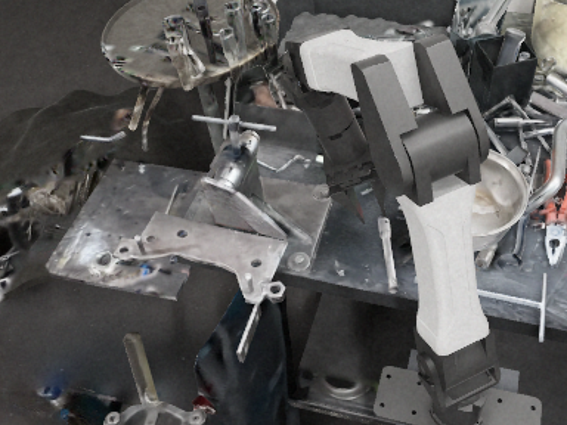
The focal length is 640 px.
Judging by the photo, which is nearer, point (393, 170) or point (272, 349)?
point (393, 170)

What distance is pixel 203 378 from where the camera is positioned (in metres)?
1.177

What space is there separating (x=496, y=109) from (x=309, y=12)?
46.3 centimetres

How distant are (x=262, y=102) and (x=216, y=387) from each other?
0.534 meters

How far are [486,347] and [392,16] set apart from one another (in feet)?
2.658

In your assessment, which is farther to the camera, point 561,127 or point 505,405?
point 561,127

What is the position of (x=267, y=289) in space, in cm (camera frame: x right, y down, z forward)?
(-2.0, 10.0, 83.0)

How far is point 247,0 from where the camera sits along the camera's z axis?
947 mm

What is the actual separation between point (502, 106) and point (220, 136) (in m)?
0.512

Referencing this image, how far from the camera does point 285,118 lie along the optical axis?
1.067 m

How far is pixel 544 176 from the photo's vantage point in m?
1.008

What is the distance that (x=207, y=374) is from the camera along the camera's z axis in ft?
3.830

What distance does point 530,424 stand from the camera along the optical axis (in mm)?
759

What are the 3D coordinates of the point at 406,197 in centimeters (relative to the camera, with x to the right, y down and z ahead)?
(11.4, -1.4, 59.0)

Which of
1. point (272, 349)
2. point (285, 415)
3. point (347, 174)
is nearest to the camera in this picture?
point (347, 174)

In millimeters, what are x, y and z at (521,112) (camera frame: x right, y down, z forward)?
(414, -173, 1095)

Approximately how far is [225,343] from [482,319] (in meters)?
0.541

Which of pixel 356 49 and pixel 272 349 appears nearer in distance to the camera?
pixel 356 49

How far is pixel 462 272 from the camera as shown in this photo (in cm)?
62.8

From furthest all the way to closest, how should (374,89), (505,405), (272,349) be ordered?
(272,349) → (505,405) → (374,89)

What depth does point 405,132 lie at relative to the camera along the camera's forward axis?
54.9 centimetres

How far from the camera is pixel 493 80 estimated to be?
3.539 ft

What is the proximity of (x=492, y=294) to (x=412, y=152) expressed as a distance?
1.355ft
